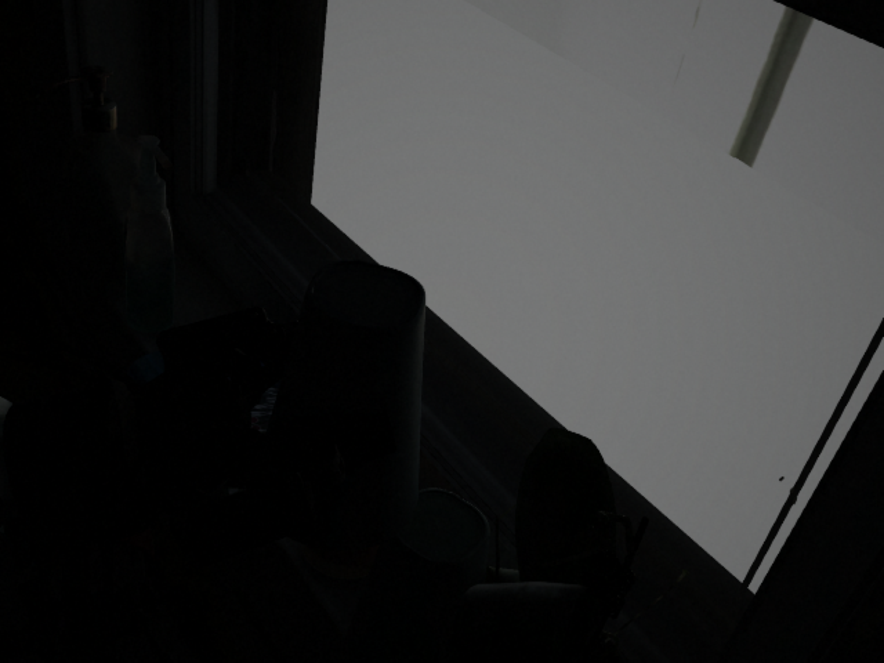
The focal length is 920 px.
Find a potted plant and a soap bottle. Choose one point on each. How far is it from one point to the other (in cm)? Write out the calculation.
Potted plant: pixel (569, 569), depth ≈ 49.0 cm
Soap bottle: pixel (144, 289), depth ≈ 79.0 cm
Difference in the image plane ≈ 36.2 cm
Depth difference = 79.0 − 49.0 = 30.0 cm
Distance = √(difference in the image plane² + depth difference²) = √(36.2² + 30.0²) = 47.0 cm
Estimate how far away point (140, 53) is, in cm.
85.3
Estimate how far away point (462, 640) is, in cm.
39.0
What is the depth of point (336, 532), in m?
0.458
